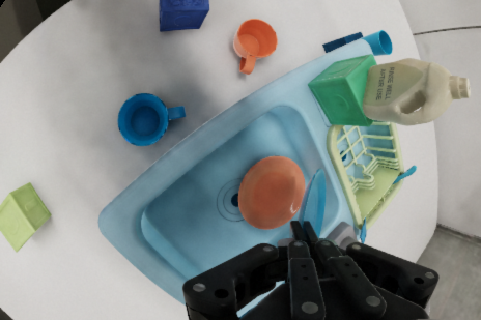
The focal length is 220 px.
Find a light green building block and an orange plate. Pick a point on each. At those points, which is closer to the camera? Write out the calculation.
Light green building block: pixel (21, 210), depth ≈ 12.6 cm
Orange plate: pixel (269, 180), depth ≈ 27.8 cm
Comparison: 12.6 < 27.8
Closer to the camera: light green building block
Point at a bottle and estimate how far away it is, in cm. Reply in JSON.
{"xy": [432, 92], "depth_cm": 11.4}
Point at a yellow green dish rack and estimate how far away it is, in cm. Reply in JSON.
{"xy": [368, 191], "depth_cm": 33.0}
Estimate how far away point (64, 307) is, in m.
0.199
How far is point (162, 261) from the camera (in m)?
0.177
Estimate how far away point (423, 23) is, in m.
0.403
